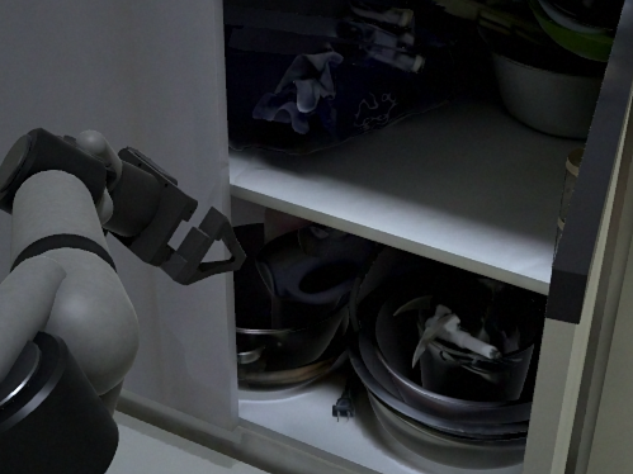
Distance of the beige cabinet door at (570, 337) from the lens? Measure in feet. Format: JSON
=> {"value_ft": 2.3}
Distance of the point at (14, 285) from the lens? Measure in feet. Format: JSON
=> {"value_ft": 2.1}
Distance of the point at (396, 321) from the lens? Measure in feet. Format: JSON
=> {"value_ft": 5.4}
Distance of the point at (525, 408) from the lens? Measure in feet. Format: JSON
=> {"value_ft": 4.9}
